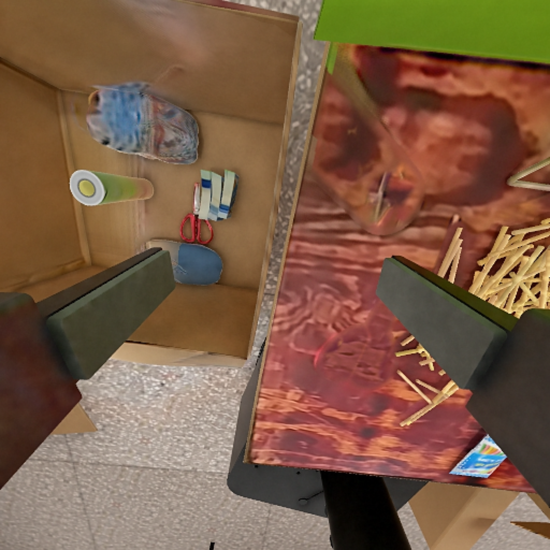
1. Advance the TCP 20 centimeters along its approach direction: would it remain short of the thin bent rod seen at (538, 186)?
(A) No
(B) Yes
A
2. Along the approach axis only, how far from the fingertips to the yellow stick seen at (514, 257)?
(A) 5.5 centimeters
(B) 21.6 centimeters
(C) 10.9 centimeters
C
3. What is the distance between the camera and point (202, 53)?
(A) 28.9 centimeters
(B) 16.8 centimeters
(C) 5.7 centimeters
(D) 9.8 centimeters
A
4. what in-plane offset gets the end effector aligned with the thin bent rod in the wrist cam view
(A) 23.4 centimeters left; 3.2 centimeters up
(B) 23.4 centimeters right; 3.2 centimeters up
(C) 23.4 centimeters left; 3.2 centimeters down
(D) 23.4 centimeters right; 3.2 centimeters down
B
5. distance from fingertips to point (366, 23)?
(A) 18.6 centimeters
(B) 4.9 centimeters
(C) 9.5 centimeters
A
6. Which horizontal and vertical shift centers the end effector on point (422, 49)?
(A) 11.2 centimeters right; 12.8 centimeters down
(B) 11.2 centimeters left; 12.8 centimeters up
(C) 11.2 centimeters right; 12.8 centimeters up
(D) 11.2 centimeters left; 12.8 centimeters down
C
7. How far do the fingertips need to slide left or right to match up with the yellow stick seen at (514, 257)?
(A) 22.9 centimeters left
(B) 22.9 centimeters right
B
